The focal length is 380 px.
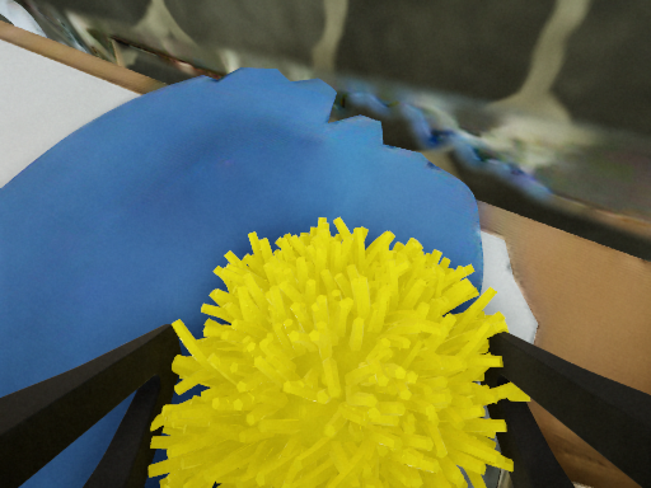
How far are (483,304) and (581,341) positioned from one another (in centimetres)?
5.3

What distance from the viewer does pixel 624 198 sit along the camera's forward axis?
0.28m

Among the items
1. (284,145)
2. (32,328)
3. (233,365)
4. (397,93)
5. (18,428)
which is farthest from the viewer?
(397,93)

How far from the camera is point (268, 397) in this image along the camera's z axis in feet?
0.30

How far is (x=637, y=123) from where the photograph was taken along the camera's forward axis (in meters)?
0.23

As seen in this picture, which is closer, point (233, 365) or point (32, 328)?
point (233, 365)

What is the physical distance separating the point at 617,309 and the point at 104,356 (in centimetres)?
16.8

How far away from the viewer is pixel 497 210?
165 mm

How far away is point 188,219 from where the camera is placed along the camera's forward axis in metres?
0.16

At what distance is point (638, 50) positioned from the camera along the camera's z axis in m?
0.21

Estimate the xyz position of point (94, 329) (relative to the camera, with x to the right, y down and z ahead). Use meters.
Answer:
(-0.082, 0.030, 0.134)

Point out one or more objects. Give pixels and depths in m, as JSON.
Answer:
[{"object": "yellow pompom", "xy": [389, 383], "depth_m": 0.092}]

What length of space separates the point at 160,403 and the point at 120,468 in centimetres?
1.7

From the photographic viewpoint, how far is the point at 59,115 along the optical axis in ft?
0.65

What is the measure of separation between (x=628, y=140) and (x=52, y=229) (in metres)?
0.33

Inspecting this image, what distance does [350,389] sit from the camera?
0.09 metres

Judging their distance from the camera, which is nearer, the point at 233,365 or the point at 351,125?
the point at 233,365

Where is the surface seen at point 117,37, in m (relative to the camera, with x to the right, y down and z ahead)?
(-0.231, -0.230, 0.420)
